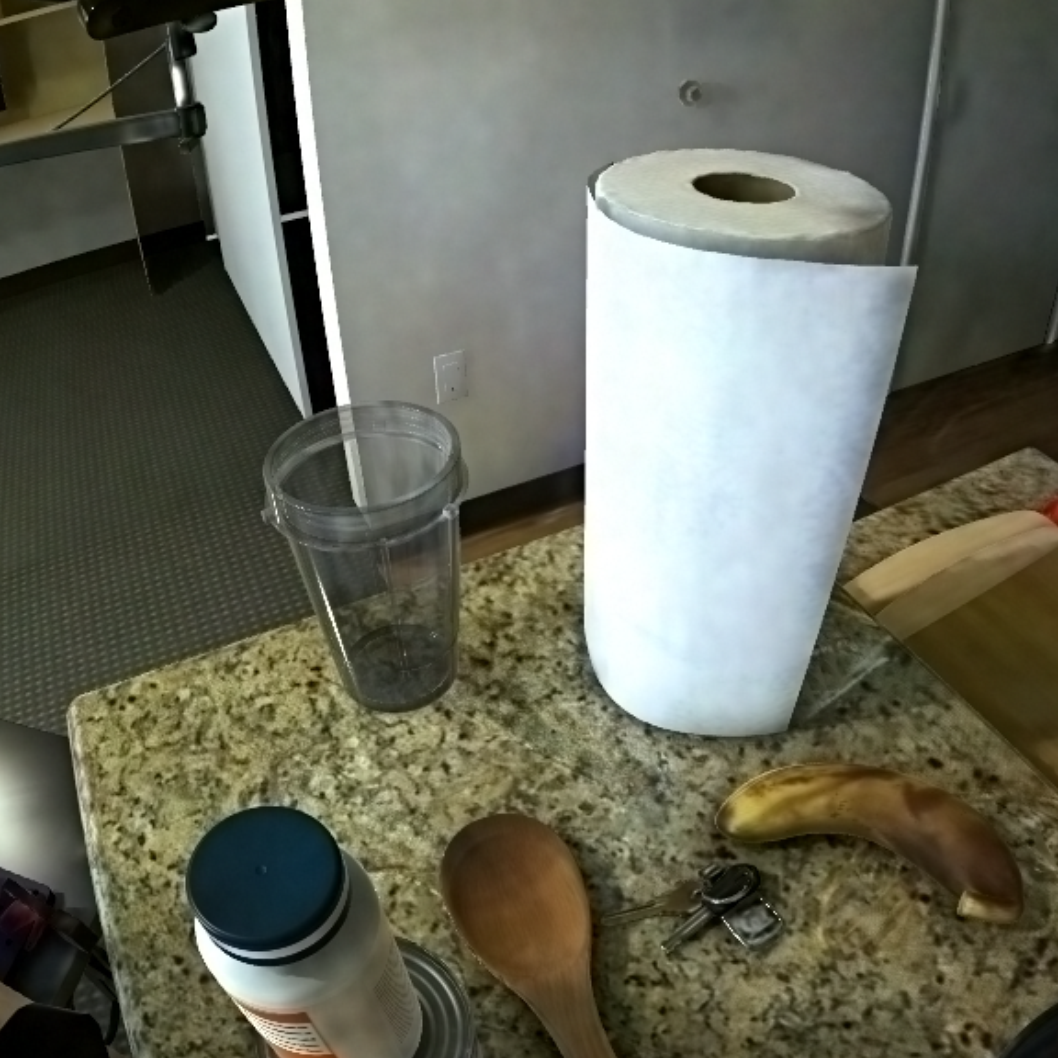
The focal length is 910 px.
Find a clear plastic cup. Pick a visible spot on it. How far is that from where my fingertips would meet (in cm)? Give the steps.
Where the fingertips would meet: at (582, 1057), depth ≈ 7.6 cm
Clear plastic cup: at (368, 559), depth ≈ 42.6 cm
Ahead = object depth - fingertip depth = 42.6 - 7.6 = 35.0 cm
Right of the fingertips ≈ -10.0 cm
Down from the fingertips ≈ -3.2 cm
Straight-line distance = √(ahead² + right² + down²) = √(35.0² + (-10.0)² + (-3.2)²) = 36.5 cm
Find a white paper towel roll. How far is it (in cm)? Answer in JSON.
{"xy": [693, 568], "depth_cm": 42.7}
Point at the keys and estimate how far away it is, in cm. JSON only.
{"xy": [761, 928], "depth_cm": 40.3}
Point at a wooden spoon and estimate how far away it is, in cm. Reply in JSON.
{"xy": [529, 913], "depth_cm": 40.4}
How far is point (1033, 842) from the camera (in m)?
0.434
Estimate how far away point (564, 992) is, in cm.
36.3
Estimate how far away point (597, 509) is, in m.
0.462
